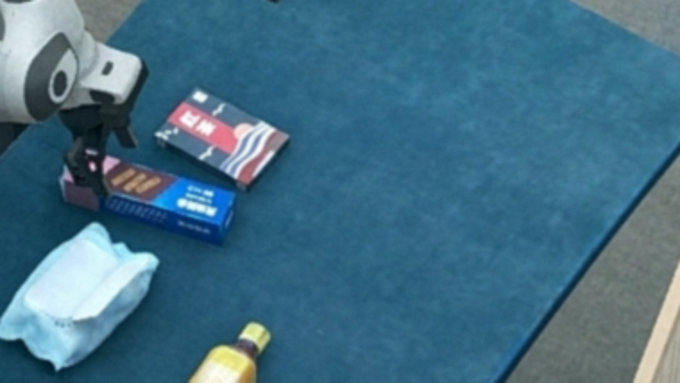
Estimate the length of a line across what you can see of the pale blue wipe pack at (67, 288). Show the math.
True span ≈ 12.1 cm
Endpoints: (39, 265), (114, 327)
Span in the image = √((114 − 39)² + (327 − 265)²) = 97 px
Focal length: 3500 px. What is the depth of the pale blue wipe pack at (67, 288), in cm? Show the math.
Depth = focal length × true span ÷ span in the image = 3500 × 12.1 ÷ 97 = 436.6 cm
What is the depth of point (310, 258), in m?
4.399
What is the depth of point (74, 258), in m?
4.319
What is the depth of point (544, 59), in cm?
460.6
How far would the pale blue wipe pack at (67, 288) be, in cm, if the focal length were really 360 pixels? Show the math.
Depth = focal length × true span ÷ span in the image = 360 × 12.1 ÷ 97 = 44.9 cm
